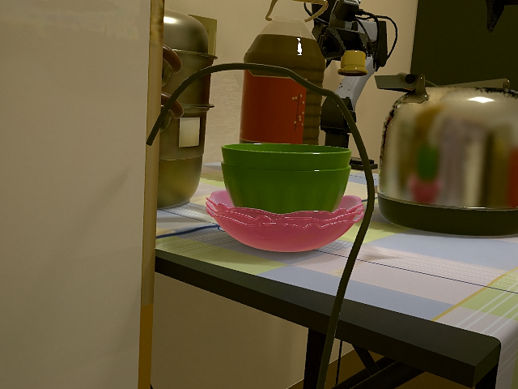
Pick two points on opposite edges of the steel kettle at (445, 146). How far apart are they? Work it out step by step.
Actual size ≈ 20.0 cm
Opposite edges: (445, 85), (445, 234)
Size in pixels = 234 − 85 = 149 px
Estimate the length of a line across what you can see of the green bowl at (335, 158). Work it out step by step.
Actual size ≈ 14.0 cm
Opposite edges: (222, 156), (350, 156)
Size in pixels = 350 − 222 = 128 px
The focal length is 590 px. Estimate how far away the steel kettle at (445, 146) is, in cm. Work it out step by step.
Distance from the camera = focal length × actual size ÷ size in pixels = 590 × 20.0 ÷ 149 = 79.2 cm
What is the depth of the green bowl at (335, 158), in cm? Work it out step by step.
Distance from the camera = focal length × actual size ÷ size in pixels = 590 × 14.0 ÷ 128 = 64.5 cm
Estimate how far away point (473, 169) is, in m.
0.756
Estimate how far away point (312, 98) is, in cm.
109.1
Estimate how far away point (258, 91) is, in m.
1.082
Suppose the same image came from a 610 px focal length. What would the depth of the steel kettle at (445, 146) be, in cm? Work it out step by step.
Distance from the camera = focal length × actual size ÷ size in pixels = 610 × 20.0 ÷ 149 = 81.9 cm
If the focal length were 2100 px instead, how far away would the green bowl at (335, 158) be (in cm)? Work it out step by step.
Distance from the camera = focal length × actual size ÷ size in pixels = 2100 × 14.0 ÷ 128 = 229.7 cm
